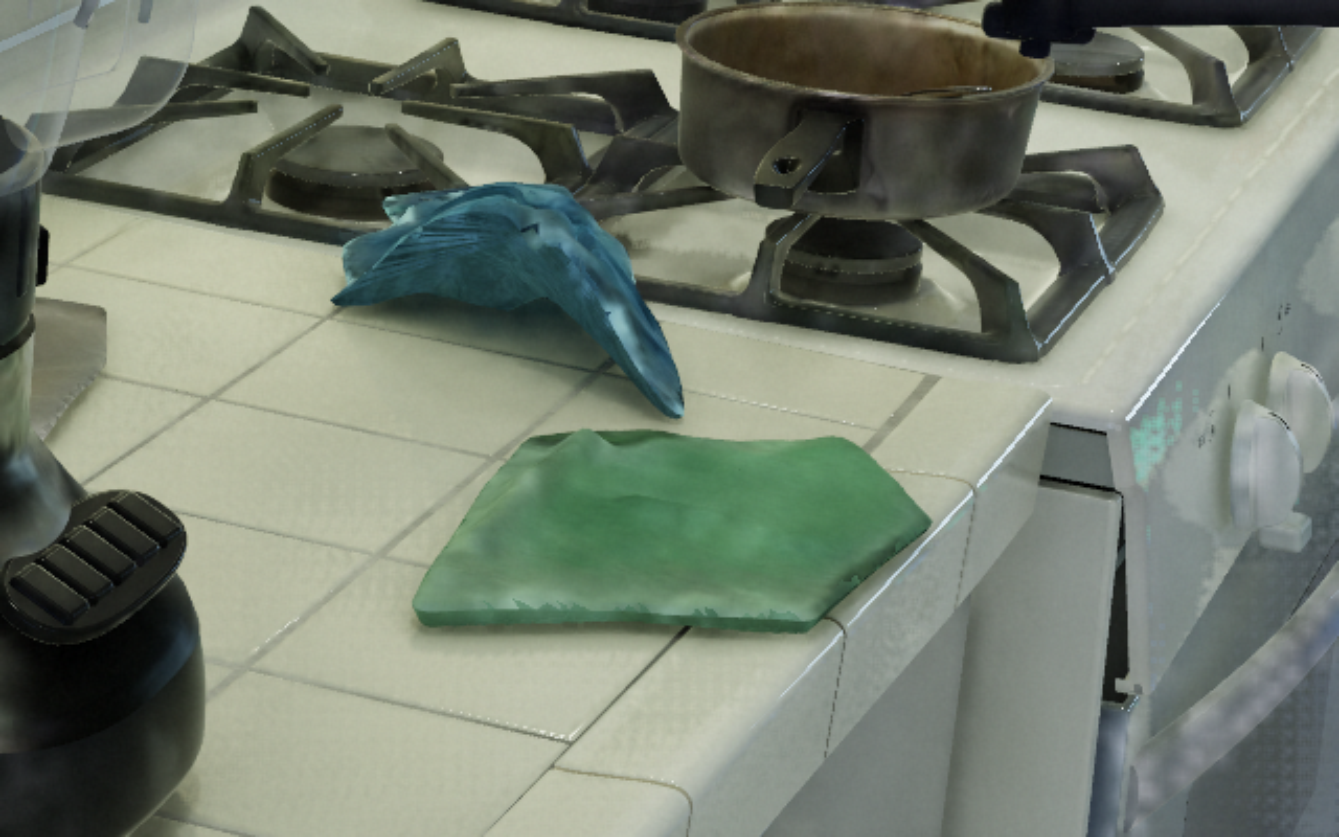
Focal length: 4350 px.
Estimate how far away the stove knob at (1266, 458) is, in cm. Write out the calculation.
Real size ≈ 5.1 cm
Endpoints: (1266, 408), (1266, 526)
Apparent size = 526 - 408 = 118 px
Depth = focal length · real size / apparent size = 4350 · 5.1 / 118 = 188.0 cm
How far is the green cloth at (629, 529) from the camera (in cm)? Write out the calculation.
Real size ≈ 16.2 cm
Endpoints: (458, 526), (922, 535)
Apparent size = √((922 - 458)² + (535 - 526)²) = 464 px
Depth = focal length · real size / apparent size = 4350 · 16.2 / 464 = 151.9 cm
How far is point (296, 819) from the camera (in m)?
1.245
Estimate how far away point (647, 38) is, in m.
2.177
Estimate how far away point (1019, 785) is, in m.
1.729
